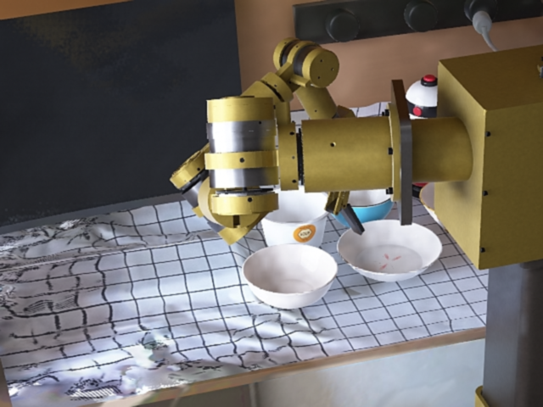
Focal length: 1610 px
Tell me how far into the scene the white bowl at x=293, y=270 sits, measured from the camera. [metres] Return JSON.
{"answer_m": 2.88}
Estimate the distance from the camera to the surface at x=328, y=199. [metres] Return JSON.
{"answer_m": 2.81}
How much farther from the camera is the surface at x=417, y=194 than the surface at x=304, y=91? [metres] Return JSON.
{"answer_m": 0.44}
Need the closer of the surface at x=56, y=77 and the surface at x=532, y=187 to the camera. Return JSON.
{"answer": "surface at x=532, y=187"}
Range to the white dish at x=385, y=251? [metres] Return JSON.
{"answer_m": 2.95}
